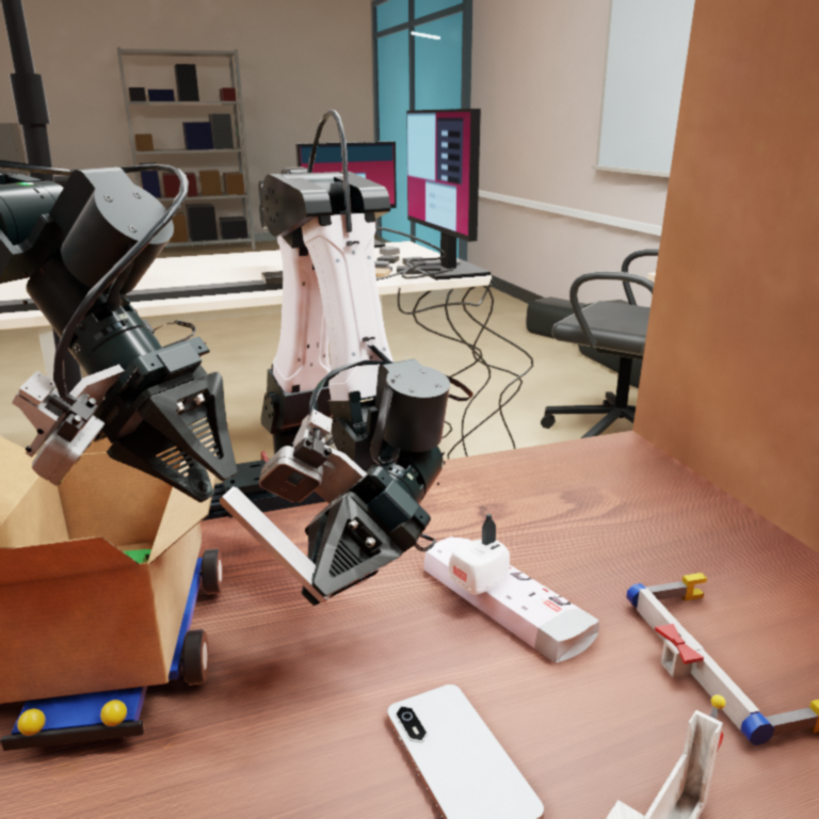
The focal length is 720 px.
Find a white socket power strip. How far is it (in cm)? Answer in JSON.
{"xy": [558, 629], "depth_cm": 69.2}
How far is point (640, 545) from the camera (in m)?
0.873
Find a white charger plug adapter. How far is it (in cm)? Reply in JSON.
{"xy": [492, 565], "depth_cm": 74.1}
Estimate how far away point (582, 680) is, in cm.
66.5
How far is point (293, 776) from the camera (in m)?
0.571
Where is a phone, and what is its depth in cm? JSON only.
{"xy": [493, 788], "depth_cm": 54.9}
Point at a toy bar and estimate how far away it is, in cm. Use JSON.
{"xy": [696, 659], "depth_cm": 64.4}
